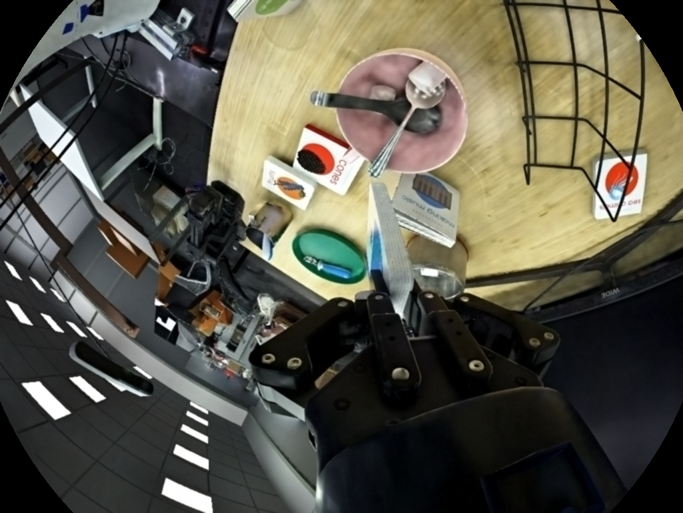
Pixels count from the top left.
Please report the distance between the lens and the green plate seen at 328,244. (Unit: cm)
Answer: ~56.2 cm
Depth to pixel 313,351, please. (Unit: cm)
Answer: ~10.6 cm
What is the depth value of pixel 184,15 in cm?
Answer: ~23.1 cm
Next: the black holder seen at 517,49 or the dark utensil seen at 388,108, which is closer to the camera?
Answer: the black holder
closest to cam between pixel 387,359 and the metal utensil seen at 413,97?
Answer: pixel 387,359
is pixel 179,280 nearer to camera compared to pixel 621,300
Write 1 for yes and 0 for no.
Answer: 0
